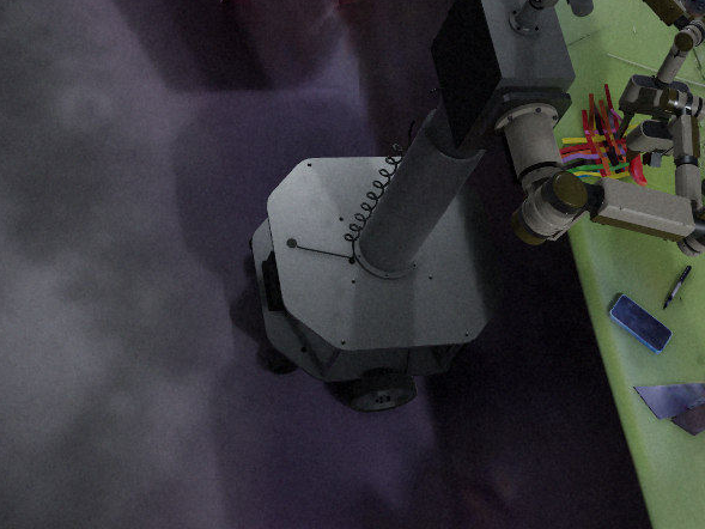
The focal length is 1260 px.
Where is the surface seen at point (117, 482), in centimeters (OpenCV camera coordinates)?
(-61.0, 56.8, 328.7)

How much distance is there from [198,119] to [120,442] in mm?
1064

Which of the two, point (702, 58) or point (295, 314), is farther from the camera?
point (702, 58)

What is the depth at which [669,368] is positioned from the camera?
297.3 cm

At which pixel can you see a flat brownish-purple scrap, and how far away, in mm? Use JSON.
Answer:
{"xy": [700, 418], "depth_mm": 2903}

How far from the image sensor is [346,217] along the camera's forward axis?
134.54 inches

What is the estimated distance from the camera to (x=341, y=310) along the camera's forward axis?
3282 mm

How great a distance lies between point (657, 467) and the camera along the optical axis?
9.324ft

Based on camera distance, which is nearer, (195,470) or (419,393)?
(195,470)

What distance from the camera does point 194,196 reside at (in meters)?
3.737

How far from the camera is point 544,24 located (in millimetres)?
2579

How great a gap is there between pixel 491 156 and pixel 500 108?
1594 millimetres

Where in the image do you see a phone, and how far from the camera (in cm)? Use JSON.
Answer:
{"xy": [650, 339], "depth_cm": 297.8}

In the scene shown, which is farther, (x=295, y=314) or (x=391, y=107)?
(x=391, y=107)

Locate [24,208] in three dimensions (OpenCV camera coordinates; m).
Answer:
(-0.927, -0.157, 3.573)

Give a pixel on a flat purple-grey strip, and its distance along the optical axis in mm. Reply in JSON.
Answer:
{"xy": [674, 402], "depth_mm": 2926}

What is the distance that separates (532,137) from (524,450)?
139.2 centimetres

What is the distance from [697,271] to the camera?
3.125 m

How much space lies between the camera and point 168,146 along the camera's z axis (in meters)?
3.792

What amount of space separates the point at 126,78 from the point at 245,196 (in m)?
0.529
